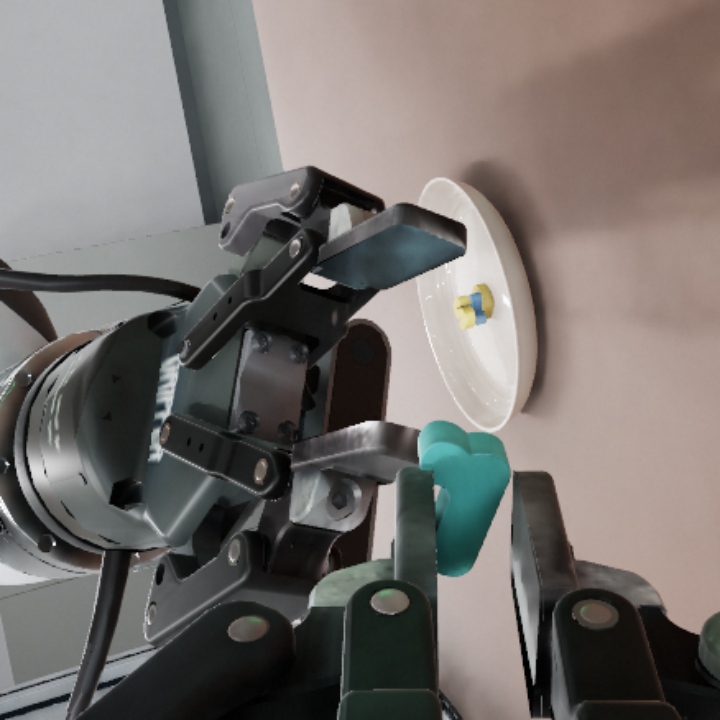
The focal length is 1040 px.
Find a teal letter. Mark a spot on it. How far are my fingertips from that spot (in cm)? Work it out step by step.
Where the fingertips would meet: pixel (467, 512), depth: about 18.6 cm
Teal letter: pixel (461, 502), depth: about 18.3 cm
Ahead = object depth - fingertip depth = 18.3 - 18.6 = -0.3 cm
Right of the fingertips: about -0.1 cm
Down from the fingertips: about -0.3 cm
Distance = sqrt(ahead^2 + right^2 + down^2) = sqrt((-0.3)^2 + (-0.1)^2 + (-0.3)^2) = 0.4 cm
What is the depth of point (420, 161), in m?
0.911
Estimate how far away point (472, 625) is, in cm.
101.6
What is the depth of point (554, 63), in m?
0.642
